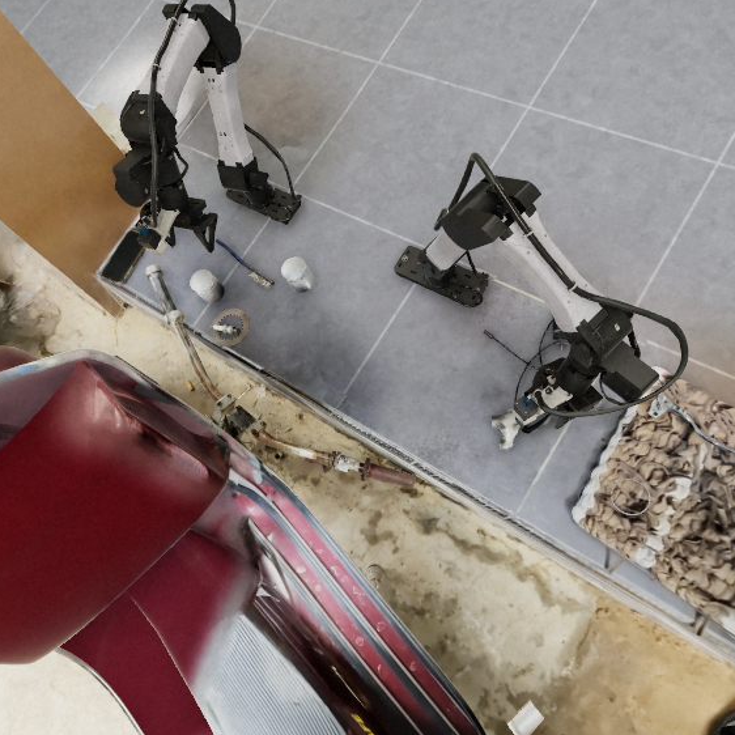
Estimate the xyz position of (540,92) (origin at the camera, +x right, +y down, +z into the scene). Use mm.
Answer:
(399, -634, 1364)

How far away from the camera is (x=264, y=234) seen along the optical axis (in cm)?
138.8

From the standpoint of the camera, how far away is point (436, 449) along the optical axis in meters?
1.108

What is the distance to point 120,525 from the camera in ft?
2.321

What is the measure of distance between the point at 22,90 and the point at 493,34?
3.531 feet

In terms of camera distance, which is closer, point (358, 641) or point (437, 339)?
point (358, 641)

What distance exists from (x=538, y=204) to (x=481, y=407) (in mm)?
478

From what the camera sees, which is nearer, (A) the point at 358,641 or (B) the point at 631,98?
(A) the point at 358,641

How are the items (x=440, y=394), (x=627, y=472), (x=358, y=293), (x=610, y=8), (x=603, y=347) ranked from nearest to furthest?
(x=603, y=347)
(x=627, y=472)
(x=440, y=394)
(x=358, y=293)
(x=610, y=8)

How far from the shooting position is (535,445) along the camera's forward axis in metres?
1.073

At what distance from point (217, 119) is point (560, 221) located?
0.753m

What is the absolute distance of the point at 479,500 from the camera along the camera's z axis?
1055 mm

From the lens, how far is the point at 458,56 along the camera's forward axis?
1454 millimetres

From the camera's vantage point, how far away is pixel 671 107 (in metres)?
1.275

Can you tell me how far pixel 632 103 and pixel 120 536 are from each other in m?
1.340

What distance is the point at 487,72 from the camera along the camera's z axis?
4.652 ft

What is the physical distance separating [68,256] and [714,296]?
142.5cm

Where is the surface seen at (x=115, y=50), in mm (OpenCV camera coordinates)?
(-774, -967, 1764)

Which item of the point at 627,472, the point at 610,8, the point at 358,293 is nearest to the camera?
the point at 627,472

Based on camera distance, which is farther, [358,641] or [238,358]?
[238,358]

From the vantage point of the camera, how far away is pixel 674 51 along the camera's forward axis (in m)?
1.320

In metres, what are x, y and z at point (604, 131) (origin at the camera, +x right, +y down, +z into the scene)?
(0.519, -0.514, 1.292)

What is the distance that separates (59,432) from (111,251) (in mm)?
981
